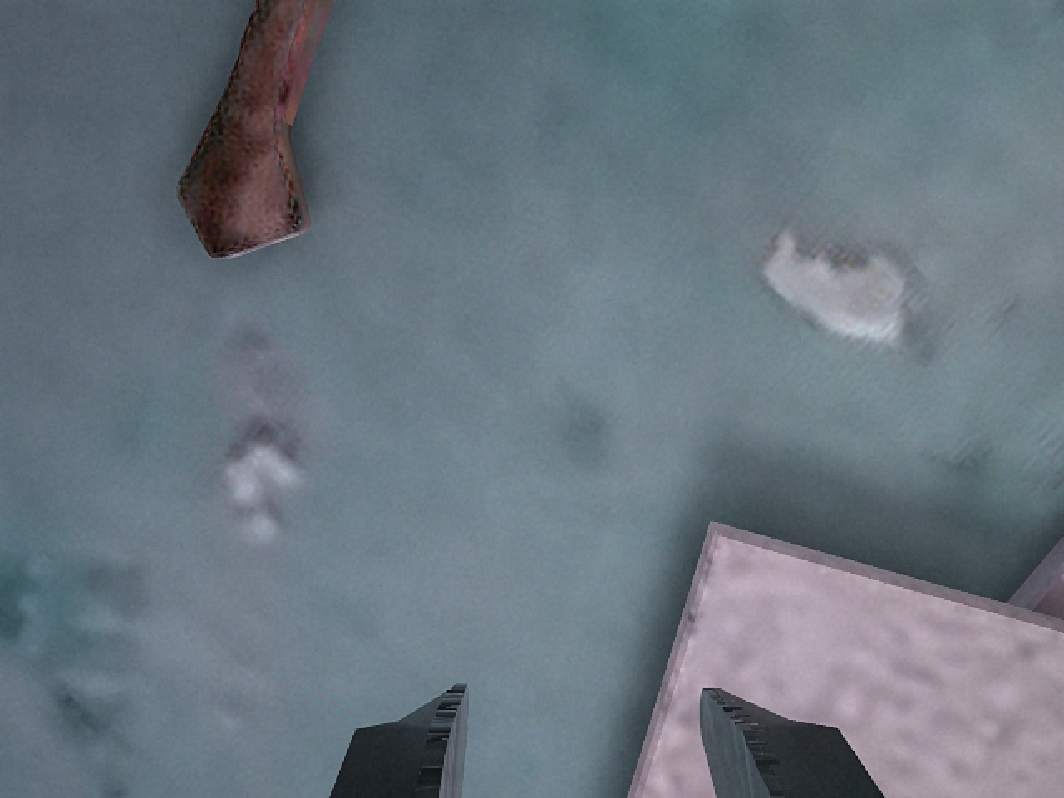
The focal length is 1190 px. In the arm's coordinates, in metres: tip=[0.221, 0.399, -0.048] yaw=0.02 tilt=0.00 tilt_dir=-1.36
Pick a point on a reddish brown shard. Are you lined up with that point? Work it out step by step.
Reddish brown shard: pixel (250, 183)
Spot straight below the gripper: (575, 632)
Gap right in the picture: about -0.056 m
Gap up in the picture: about 0.082 m
Picture right, in the arm's axes = (cos(yaw), sin(yaw)) = (cos(0.02), sin(0.02)) = (1.000, 0.020)
Picture up, in the arm's axes = (-sin(yaw), cos(yaw)) = (-0.020, 1.000)
Move = gap right * picture right + gap up * picture up = -0.056 * (1.000, 0.020) + 0.082 * (-0.020, 1.000) = (-0.058, 0.081) m
New position = tip + move = (0.221, 0.399) + (-0.058, 0.081) = (0.163, 0.480) m
Length of the move = sqrt((-0.058)^2 + 0.081^2) = 0.100 m
Lined up (within 0.02 m)? 0.100 >= 0.02, so no
